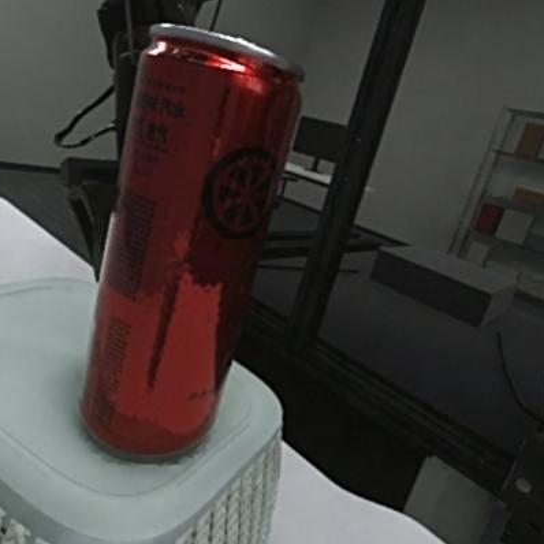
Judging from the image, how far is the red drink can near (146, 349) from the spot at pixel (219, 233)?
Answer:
4.6 cm
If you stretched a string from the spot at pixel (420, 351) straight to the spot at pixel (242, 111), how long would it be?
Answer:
56.7 cm
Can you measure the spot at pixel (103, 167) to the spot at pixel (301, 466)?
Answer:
27.4 cm
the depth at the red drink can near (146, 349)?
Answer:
14.3 cm
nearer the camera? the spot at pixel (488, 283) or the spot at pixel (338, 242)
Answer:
the spot at pixel (338, 242)
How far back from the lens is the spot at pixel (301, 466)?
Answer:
33.7 cm
